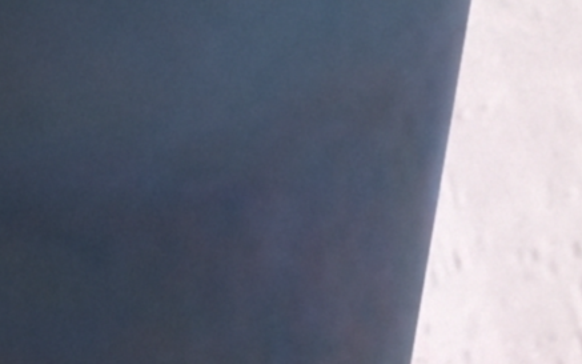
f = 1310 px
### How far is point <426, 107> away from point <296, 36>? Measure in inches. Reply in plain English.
About 0.9 in apart.

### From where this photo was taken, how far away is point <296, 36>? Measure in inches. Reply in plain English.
It's 3.6 in away.

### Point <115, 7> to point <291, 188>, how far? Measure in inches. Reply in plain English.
I'd say 0.9 in.

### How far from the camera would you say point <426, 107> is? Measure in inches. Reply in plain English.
Point <426, 107> sits about 4.3 in away.

